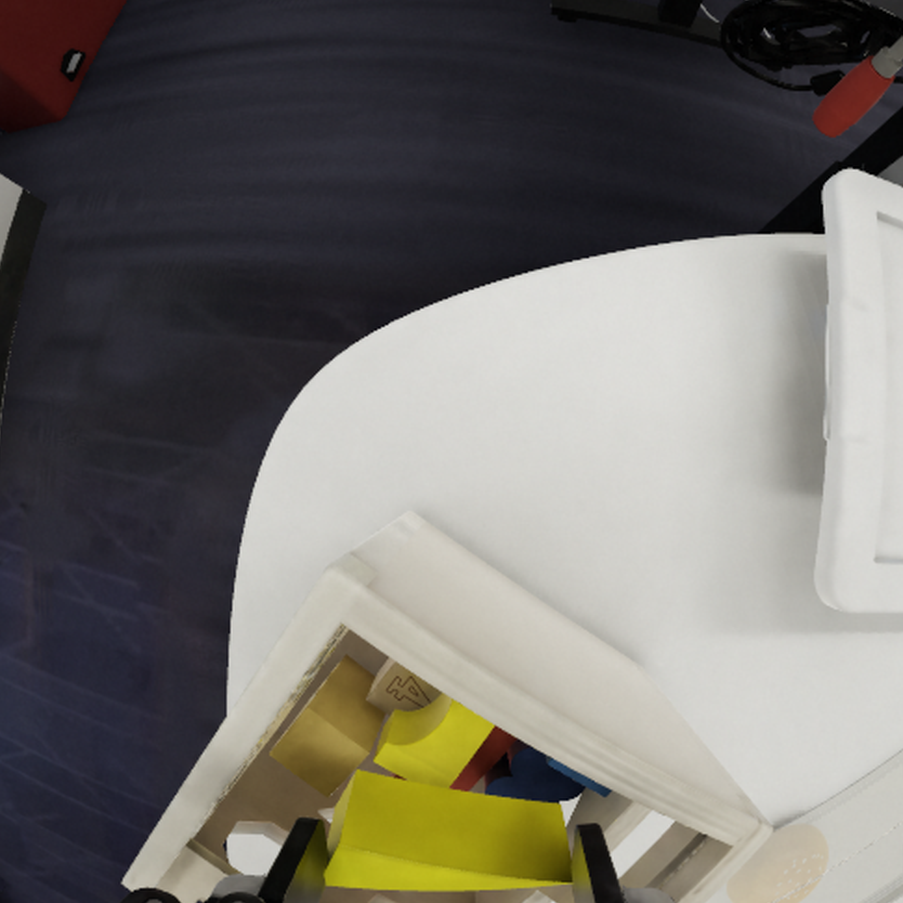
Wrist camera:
the tall yellow block located at (324,762) lateral position vs fingertips: 0.048 m to the left
the tall yellow block located at (324,762) ahead of fingertips along the gripper's axis: 0.048 m
